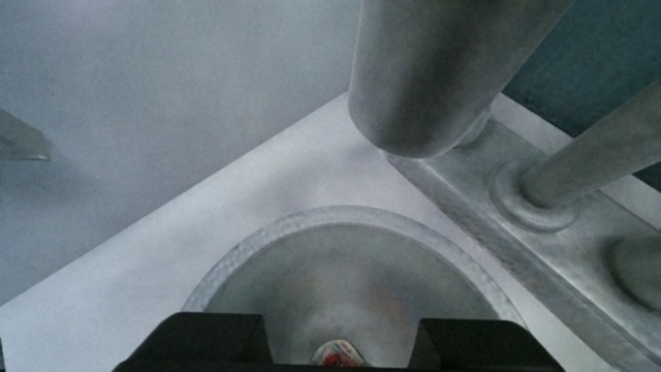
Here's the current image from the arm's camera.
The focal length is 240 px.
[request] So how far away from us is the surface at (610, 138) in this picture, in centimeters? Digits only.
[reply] 7.3
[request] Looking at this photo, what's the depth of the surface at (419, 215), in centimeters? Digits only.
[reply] 12.8
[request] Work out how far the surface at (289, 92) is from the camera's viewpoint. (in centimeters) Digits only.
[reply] 13.7
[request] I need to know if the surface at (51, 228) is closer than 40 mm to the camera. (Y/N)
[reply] N
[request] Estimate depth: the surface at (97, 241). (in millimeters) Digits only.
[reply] 125
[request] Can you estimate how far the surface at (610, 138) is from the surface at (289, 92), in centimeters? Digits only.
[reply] 13.0
